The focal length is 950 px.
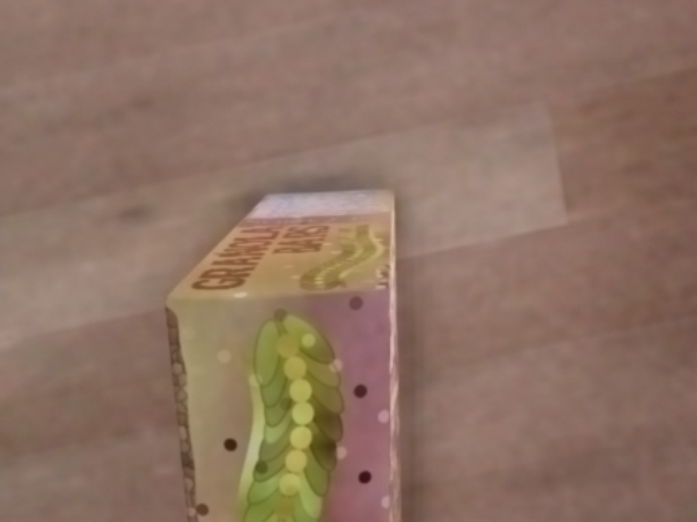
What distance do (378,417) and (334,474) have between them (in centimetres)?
1.2

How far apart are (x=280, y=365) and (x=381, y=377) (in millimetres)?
16

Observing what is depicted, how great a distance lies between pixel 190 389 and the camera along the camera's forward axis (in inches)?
5.80

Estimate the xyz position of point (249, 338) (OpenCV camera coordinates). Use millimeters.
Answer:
(-15, 12, 145)

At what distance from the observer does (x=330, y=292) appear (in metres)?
0.144

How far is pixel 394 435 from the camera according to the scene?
0.862 feet

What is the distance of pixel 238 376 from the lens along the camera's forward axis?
5.76 inches

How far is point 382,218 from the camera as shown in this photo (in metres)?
0.211

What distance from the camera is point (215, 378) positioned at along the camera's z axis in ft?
0.481

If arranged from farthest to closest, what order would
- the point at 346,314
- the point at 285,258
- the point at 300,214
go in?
the point at 300,214, the point at 285,258, the point at 346,314

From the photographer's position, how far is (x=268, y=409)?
147 millimetres

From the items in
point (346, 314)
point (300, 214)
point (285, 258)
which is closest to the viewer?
point (346, 314)

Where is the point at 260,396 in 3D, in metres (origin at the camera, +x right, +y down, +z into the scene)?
(-0.014, 0.021, 0.147)

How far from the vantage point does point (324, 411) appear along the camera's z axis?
148 millimetres

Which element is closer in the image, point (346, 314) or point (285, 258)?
point (346, 314)

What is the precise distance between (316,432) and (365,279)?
0.083ft

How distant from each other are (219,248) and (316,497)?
5.6cm

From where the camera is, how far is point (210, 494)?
151 mm

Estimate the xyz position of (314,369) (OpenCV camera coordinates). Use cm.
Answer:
(-0.5, 1.7, 14.6)

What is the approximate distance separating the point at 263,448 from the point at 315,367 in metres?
0.016
